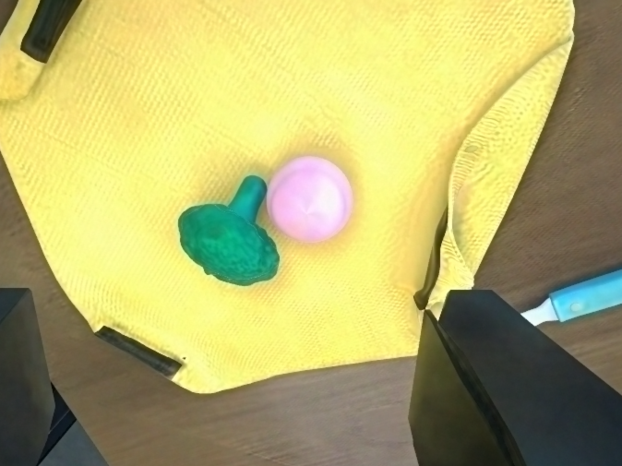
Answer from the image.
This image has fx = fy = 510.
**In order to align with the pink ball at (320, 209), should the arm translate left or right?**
Right!

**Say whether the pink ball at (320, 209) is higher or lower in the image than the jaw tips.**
In the image, the pink ball at (320, 209) appears higher than the jaw tips.

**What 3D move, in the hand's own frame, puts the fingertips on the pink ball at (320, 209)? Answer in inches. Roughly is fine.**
The gripper should go 1 in to the right, 2 in down and 6 in forward.

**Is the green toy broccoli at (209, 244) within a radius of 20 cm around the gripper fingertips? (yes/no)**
yes

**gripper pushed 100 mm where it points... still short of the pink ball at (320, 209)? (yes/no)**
yes

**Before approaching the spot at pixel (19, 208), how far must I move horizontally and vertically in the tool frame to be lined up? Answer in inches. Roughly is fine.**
In the gripper's own frame, pointing the fingers straight at the spot at pixel (19, 208) calls for a shift of 6 in to the left and 3 in down.

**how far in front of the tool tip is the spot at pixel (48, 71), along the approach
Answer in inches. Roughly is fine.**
9 in in the pointing direction.

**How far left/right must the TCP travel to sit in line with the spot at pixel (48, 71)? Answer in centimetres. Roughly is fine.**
About 11 cm to the left.

